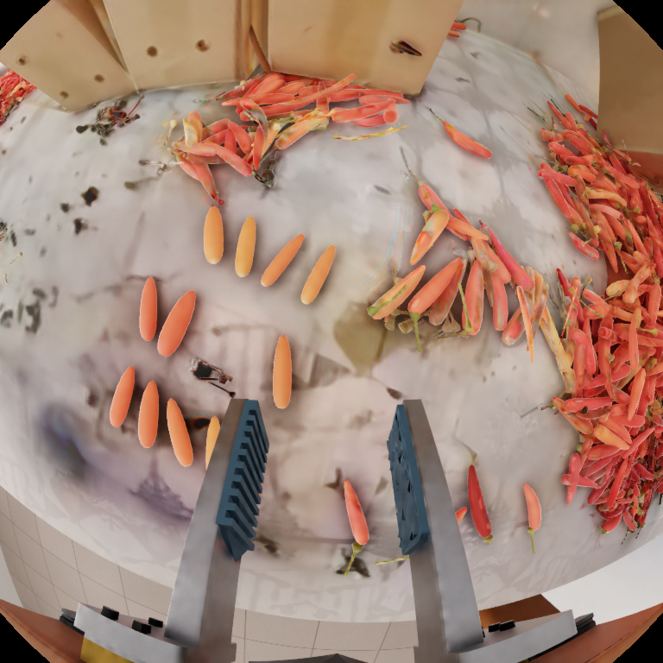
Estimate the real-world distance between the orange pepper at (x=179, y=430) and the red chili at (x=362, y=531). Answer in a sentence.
Measured point to point, the orange pepper at (x=179, y=430) and the red chili at (x=362, y=531) are 0.138 metres apart.

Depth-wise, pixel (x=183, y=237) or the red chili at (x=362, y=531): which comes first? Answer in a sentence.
Weighing pixel (x=183, y=237) against the red chili at (x=362, y=531) for camera distance, the nearer is the red chili at (x=362, y=531).

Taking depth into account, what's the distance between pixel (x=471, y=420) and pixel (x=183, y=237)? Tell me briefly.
Straight-line distance, pixel (x=471, y=420) to pixel (x=183, y=237): 0.251 metres.

